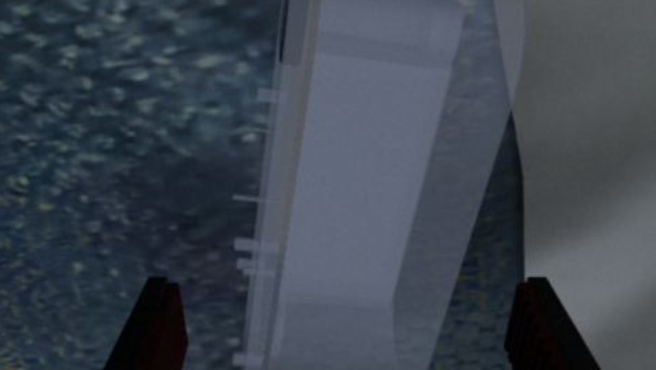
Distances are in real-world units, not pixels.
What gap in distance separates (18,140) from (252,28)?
0.105 meters

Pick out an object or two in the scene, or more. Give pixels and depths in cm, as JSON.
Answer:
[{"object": "translucent tank", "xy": [352, 35], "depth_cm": 16.1}]

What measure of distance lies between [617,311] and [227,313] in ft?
0.608

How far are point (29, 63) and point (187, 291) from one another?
0.383 feet

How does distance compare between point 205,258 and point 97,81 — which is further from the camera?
point 205,258

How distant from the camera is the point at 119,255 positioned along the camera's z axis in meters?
0.270

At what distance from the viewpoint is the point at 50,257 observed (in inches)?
10.58

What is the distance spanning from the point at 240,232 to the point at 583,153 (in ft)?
0.483

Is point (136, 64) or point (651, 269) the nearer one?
point (136, 64)

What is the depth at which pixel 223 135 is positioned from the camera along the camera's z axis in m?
0.245

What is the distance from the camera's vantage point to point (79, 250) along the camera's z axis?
268 mm

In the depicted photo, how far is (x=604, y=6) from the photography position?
8.80 inches

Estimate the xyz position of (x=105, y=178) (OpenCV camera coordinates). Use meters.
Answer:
(-0.092, -0.003, 0.252)

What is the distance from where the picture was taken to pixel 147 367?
125mm

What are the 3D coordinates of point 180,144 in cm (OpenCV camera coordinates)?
(-5.9, -1.6, 24.6)

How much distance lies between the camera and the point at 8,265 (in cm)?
27.0

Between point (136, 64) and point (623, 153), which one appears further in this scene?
point (623, 153)

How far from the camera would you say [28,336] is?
0.945 feet
